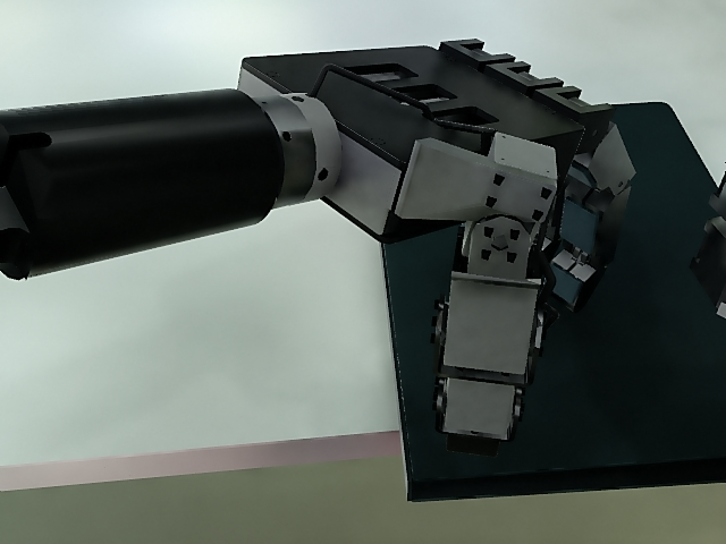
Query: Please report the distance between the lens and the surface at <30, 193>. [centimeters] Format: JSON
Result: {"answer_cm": 23.3}
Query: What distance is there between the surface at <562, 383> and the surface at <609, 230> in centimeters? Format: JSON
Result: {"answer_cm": 9.1}
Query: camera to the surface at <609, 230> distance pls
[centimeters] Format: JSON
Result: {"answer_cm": 47.1}
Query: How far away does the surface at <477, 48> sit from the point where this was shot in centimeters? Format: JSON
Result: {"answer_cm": 44.2}
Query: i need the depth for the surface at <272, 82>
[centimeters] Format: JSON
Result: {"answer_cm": 33.8}
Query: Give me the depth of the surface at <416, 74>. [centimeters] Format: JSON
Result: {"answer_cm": 38.7}
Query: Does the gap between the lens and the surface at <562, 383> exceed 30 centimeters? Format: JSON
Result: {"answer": true}
